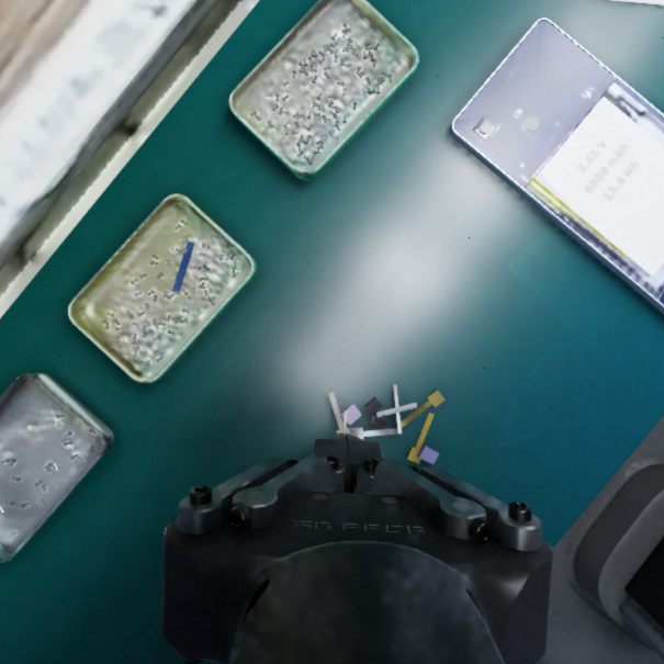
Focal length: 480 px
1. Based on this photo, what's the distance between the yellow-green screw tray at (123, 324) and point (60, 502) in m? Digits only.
0.099
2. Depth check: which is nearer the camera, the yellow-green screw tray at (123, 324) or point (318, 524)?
point (318, 524)
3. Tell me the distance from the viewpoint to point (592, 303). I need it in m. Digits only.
0.261
